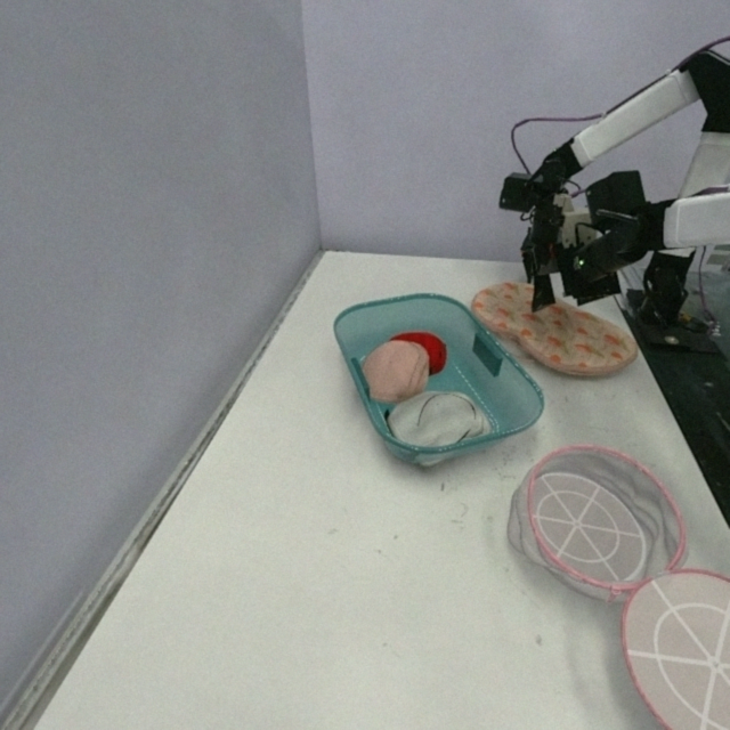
- depth of the beige pink bra at (395, 376)
Measure in cm. No need to be exact. Tell me briefly.
- Its depth is about 67 centimeters.
- The white mesh laundry bag at (673, 638) — depth? Measure in cm. No need to be exact. Tell me briefly.
- 37 centimeters from the camera.
- What's the distance between the beige pink bra at (395, 376) and the tulip print case at (503, 310)? Measure in cm. No need to be exact. Tell me briefly.
- Estimated: 33 centimeters.
- Estimate how far from the lens the surface at (549, 577) is. Measure in cm. No need to be exact. Tell me briefly.
- The camera is 48 centimeters from the surface at (549, 577).
- Which is farther out, the surface at (432, 370) or the tulip print case at (503, 310)? Tell me briefly.
- The tulip print case at (503, 310) is more distant.
- Compute the norm of the vector from the white mesh laundry bag at (673, 638) to the surface at (381, 548). Measure in cm. No need to be exact. Tell me briefly.
- roughly 29 centimeters
- Can you tell me which is farther away, the surface at (381, 548) or the surface at (723, 273)? Tell me briefly.
- The surface at (723, 273) is deeper.
- Give me the range from the camera to the surface at (668, 421). Measure in cm. No need to be exact. Tell me briefly.
- The surface at (668, 421) sits about 66 centimeters away.
